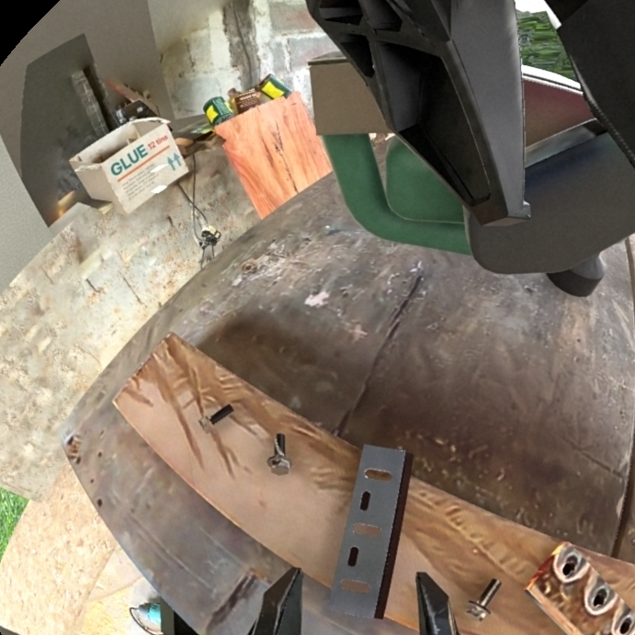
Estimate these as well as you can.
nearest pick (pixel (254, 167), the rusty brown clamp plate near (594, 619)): The rusty brown clamp plate near (594, 619)
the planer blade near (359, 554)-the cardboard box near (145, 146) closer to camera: The planer blade
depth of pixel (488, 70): 0.021 m
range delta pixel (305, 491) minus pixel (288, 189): -1.193 m
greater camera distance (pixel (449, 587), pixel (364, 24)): Pixel (449, 587)
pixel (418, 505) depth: 0.117 m
